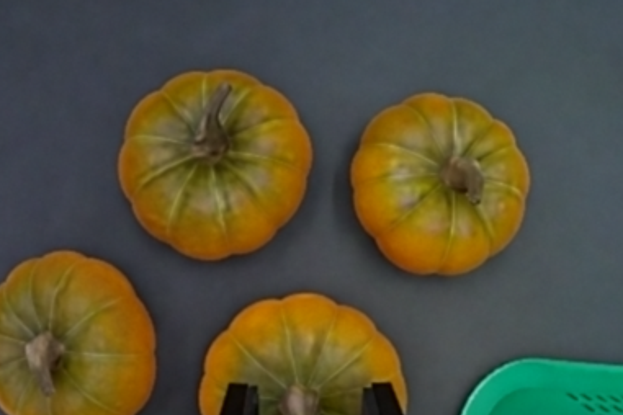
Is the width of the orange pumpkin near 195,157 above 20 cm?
no
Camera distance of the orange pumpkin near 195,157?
20.5 cm
